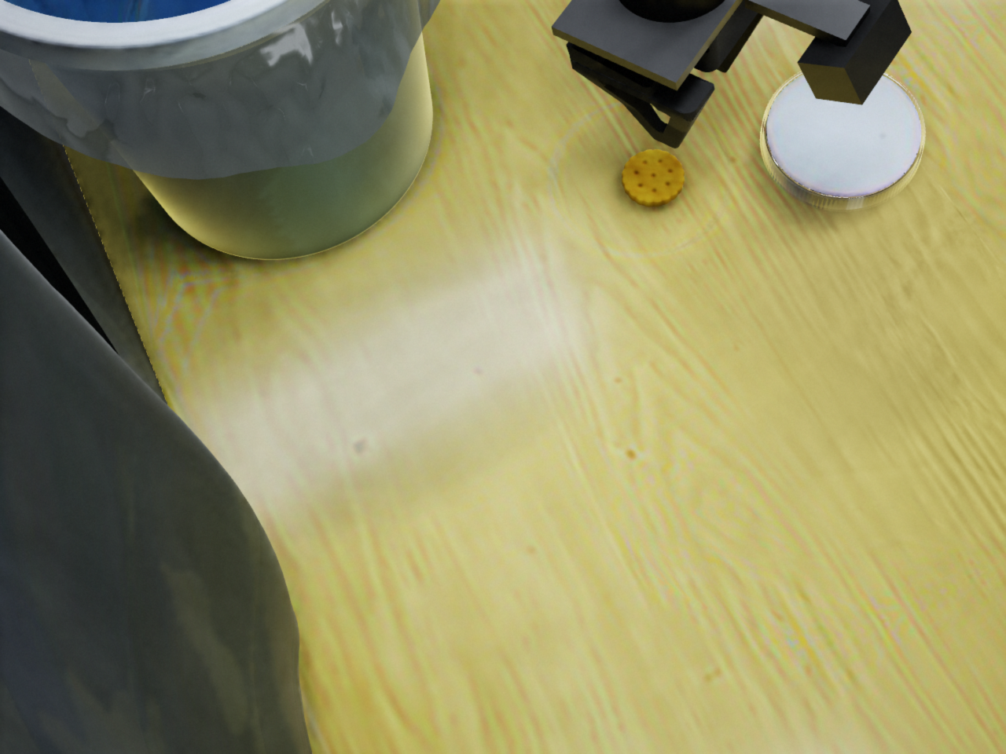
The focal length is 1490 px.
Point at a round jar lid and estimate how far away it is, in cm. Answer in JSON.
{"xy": [827, 140], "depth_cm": 80.7}
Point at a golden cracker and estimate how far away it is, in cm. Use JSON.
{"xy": [653, 183], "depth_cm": 81.5}
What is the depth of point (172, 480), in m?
0.519
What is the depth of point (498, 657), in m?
0.729
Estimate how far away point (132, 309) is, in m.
0.822
